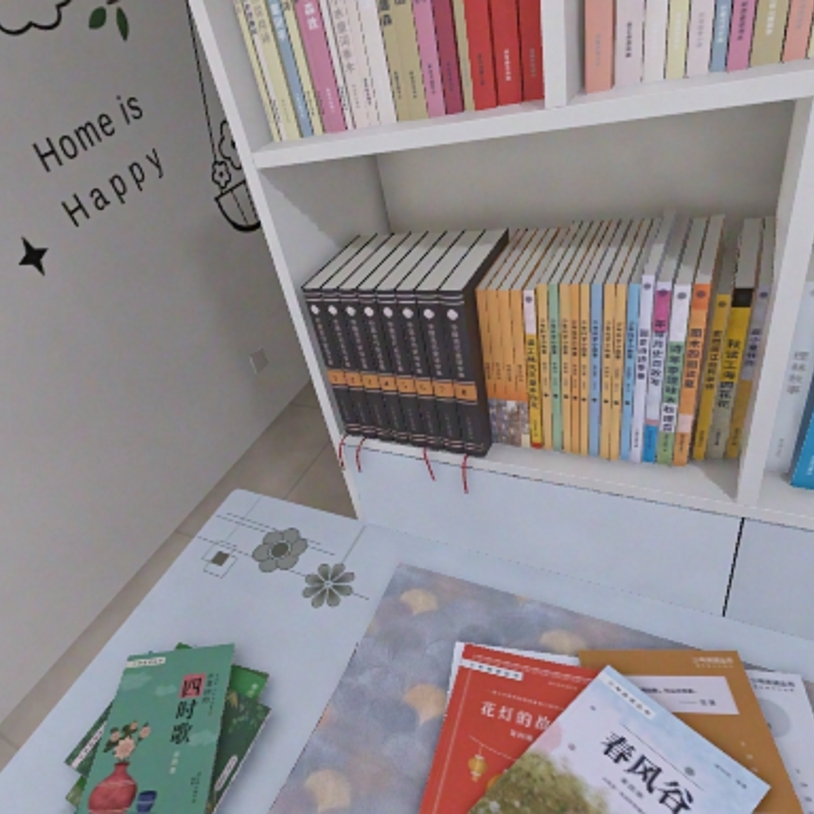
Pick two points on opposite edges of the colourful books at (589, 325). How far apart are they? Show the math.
Real size ≈ 27.8 cm
Edges: (573, 453), (604, 220)
Size in pixels = sqrt((604 - 573)^2 + (453 - 220)^2) = 235 px
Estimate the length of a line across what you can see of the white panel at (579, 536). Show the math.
Real size ≈ 49.3 cm
Edges: (358, 492), (731, 566)
Size in pixels = sqrt((731 - 358)^2 + (566 - 492)^2) = 380 px
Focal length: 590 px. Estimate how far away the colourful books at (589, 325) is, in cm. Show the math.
Depth = focal length * real size / size in pixels = 590 * 27.8 / 235 = 69.8 cm
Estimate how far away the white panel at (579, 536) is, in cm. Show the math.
Depth = focal length * real size / size in pixels = 590 * 49.3 / 380 = 76.5 cm
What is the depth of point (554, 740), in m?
0.639
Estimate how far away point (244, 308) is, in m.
2.410
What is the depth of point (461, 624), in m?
0.803
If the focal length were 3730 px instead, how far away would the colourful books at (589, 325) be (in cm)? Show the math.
Depth = focal length * real size / size in pixels = 3730 * 27.8 / 235 = 441.3 cm
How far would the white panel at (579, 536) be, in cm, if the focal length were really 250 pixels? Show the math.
Depth = focal length * real size / size in pixels = 250 * 49.3 / 380 = 32.4 cm
